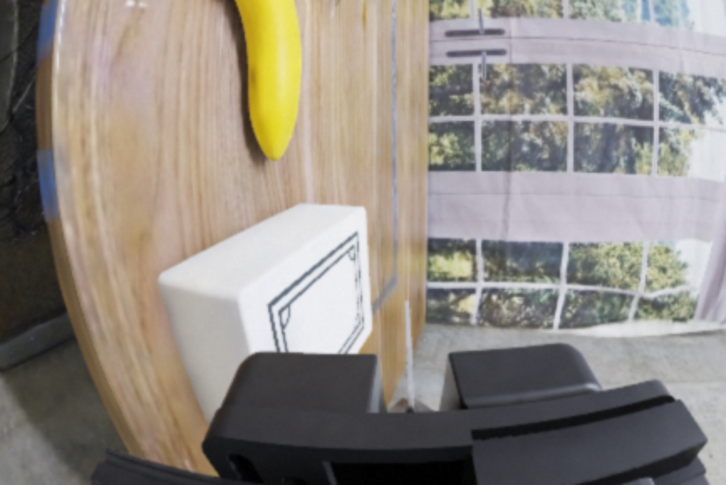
TCP to the yellow banana at pixel column 272, row 78 along tool axis: 12.4 centimetres
L/R of the yellow banana at pixel column 272, row 78 w.r.t. gripper: Left
